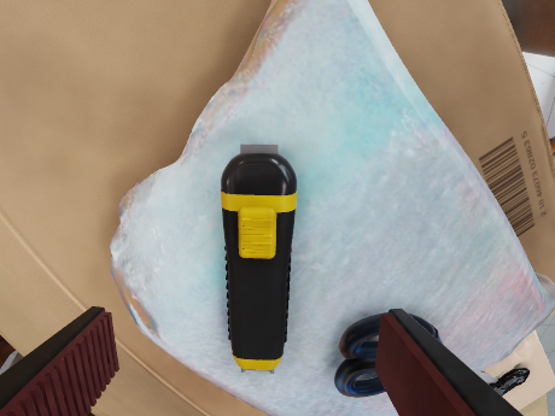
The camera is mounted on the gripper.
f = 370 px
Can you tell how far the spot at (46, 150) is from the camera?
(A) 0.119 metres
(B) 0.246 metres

B

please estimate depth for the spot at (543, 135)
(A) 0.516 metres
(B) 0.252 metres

B

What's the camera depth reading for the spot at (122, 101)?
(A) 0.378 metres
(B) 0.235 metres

B

